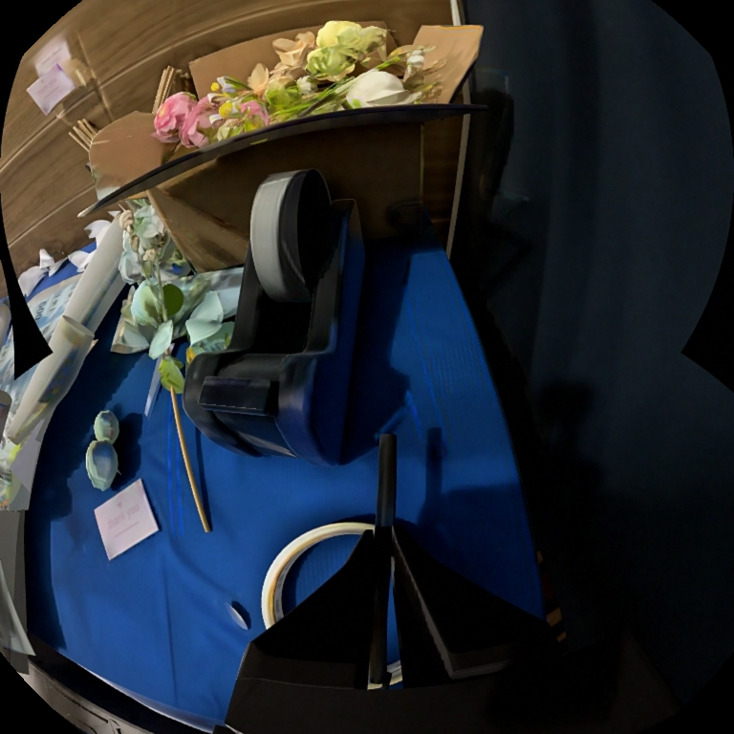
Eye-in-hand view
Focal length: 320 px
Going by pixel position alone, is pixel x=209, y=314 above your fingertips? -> yes
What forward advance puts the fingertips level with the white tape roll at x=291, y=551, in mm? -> ~21 mm
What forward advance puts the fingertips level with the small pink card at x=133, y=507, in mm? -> ~44 mm
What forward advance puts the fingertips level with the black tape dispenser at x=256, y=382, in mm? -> ~14 mm
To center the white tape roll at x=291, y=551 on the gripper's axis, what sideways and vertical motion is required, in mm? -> 42 mm left, 29 mm down
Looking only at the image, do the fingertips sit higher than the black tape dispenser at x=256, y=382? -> no
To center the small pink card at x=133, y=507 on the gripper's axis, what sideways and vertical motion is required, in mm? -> 161 mm left, 37 mm down
